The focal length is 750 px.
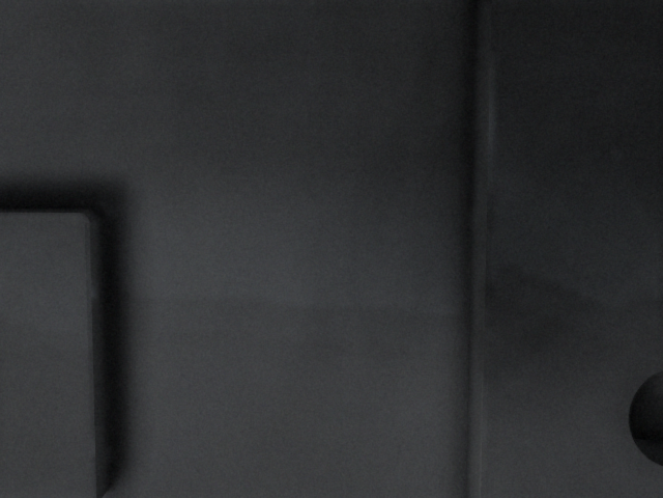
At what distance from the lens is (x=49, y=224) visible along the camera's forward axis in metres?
0.124

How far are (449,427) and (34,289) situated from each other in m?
0.075

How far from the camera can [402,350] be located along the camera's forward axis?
0.133 meters

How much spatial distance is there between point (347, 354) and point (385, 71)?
1.95 inches

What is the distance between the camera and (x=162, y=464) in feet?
0.444

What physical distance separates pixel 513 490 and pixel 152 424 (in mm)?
63

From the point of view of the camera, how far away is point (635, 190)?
0.385 feet

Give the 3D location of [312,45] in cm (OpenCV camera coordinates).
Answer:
(-0.3, -3.5, 12.9)

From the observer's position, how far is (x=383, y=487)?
0.136m

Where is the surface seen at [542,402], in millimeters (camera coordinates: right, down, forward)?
(34, 24, 120)

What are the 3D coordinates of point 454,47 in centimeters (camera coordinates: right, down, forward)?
(2.1, -3.4, 12.9)

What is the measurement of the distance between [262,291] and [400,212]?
0.091 feet

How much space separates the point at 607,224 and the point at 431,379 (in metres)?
0.040

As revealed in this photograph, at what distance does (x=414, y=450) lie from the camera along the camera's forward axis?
135mm

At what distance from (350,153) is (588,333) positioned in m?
0.049

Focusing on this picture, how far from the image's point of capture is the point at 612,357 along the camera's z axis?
12.0 cm

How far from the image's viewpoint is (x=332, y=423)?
0.442 ft

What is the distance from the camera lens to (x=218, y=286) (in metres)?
0.133
